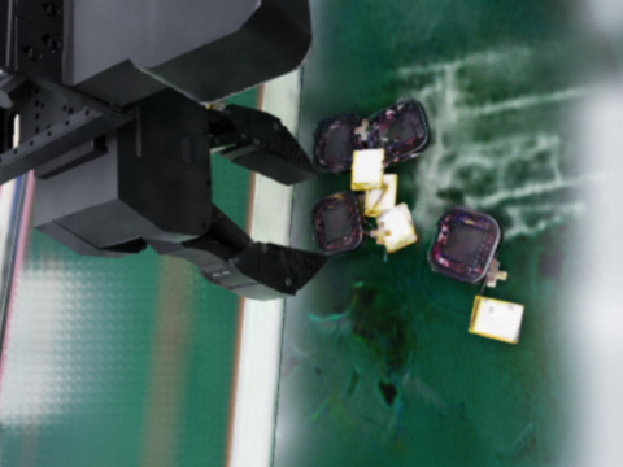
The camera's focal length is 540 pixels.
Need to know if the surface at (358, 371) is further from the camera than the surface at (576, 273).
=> Yes
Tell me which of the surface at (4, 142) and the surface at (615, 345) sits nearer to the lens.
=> surface at (4, 142)
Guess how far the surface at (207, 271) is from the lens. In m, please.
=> 0.289
